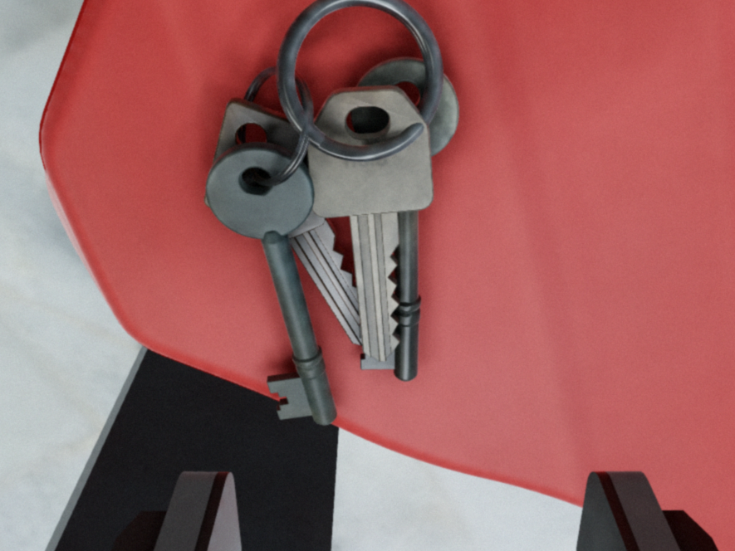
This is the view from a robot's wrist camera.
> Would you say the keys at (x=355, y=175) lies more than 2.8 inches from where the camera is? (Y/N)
Y.
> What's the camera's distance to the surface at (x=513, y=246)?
6.8 inches.
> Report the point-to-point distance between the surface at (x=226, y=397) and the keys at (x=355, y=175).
15.0 inches.
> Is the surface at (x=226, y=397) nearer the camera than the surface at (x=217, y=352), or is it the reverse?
The surface at (x=217, y=352).
